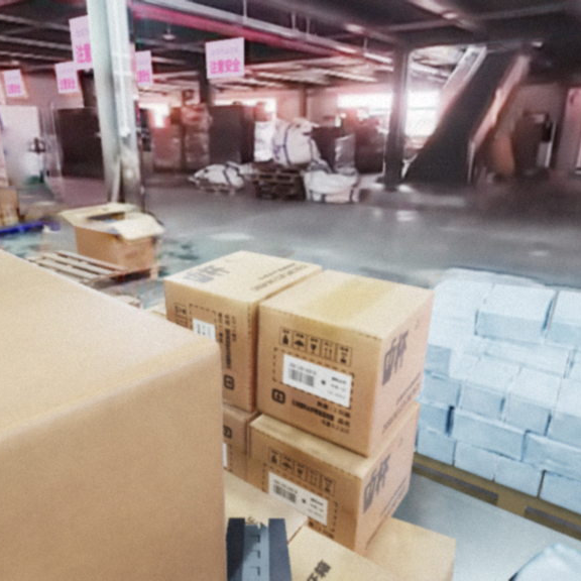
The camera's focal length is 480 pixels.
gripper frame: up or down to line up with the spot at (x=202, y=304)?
Down.
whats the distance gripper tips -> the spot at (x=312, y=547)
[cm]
27.7 cm.
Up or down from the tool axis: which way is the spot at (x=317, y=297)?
Down.
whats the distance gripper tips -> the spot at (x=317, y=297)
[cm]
38.9 cm.
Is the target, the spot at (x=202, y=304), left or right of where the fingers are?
Left.
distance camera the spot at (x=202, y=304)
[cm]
49.8 cm.
